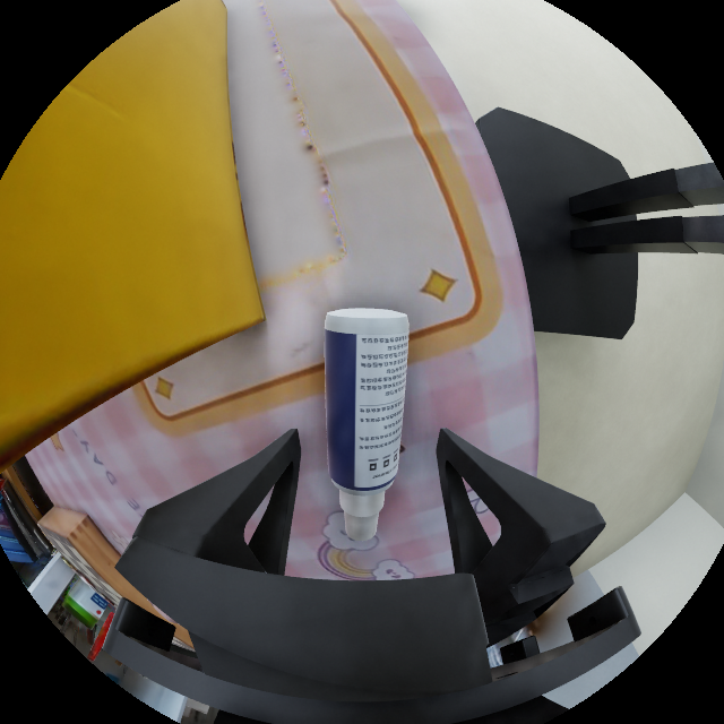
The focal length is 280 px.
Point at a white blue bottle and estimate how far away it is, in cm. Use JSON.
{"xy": [373, 350], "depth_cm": 9.1}
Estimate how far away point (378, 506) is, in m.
0.119
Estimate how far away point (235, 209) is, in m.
0.097
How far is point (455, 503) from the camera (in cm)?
9.4
